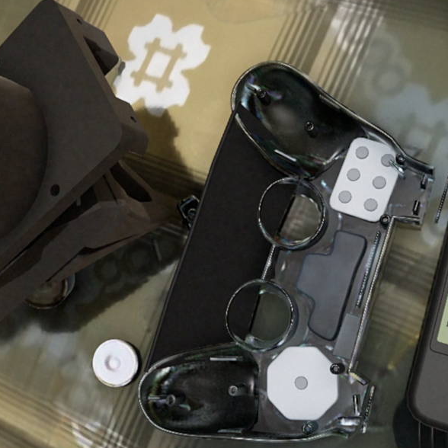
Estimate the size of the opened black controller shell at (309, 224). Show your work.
True size ≈ 14.4 cm
Opposite edges: (240, 441), (347, 107)
Size in pixels = sqrt((347 - 240)^2 + (441 - 107)^2) = 351 px
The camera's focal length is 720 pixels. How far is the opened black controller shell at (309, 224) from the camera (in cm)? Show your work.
Depth = focal length * true size / size in pixels = 720 * 14.4 / 351 = 29.5 cm
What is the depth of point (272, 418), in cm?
30.5
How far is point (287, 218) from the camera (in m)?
0.32
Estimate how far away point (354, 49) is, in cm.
32.6
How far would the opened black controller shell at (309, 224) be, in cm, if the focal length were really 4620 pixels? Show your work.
Depth = focal length * true size / size in pixels = 4620 * 14.4 / 351 = 189.5 cm
